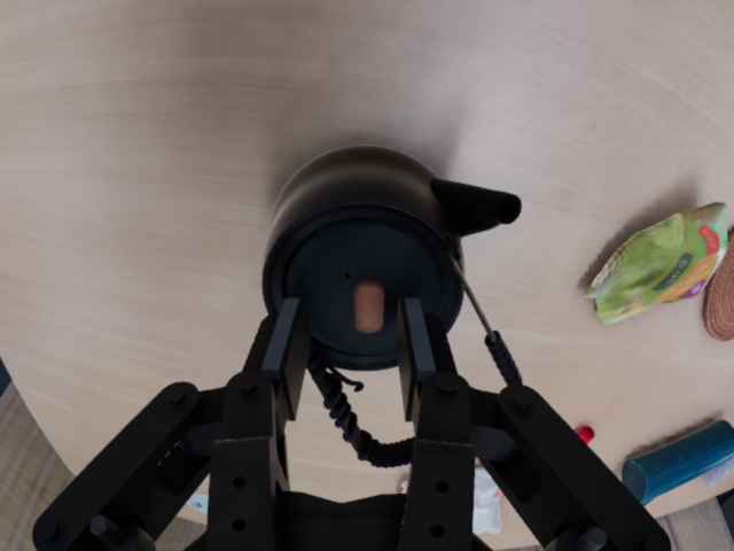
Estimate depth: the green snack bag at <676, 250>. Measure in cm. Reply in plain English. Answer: The camera is 16.7 cm from the green snack bag at <676, 250>.
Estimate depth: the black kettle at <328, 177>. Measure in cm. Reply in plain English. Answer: The camera is 13.9 cm from the black kettle at <328, 177>.
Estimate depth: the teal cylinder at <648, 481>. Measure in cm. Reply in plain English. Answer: The camera is 29.2 cm from the teal cylinder at <648, 481>.
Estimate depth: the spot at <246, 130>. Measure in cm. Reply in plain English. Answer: The camera is 17.2 cm from the spot at <246, 130>.
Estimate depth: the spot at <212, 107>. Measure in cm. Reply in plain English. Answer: The camera is 16.5 cm from the spot at <212, 107>.
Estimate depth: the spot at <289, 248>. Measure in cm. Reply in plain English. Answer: The camera is 13.2 cm from the spot at <289, 248>.
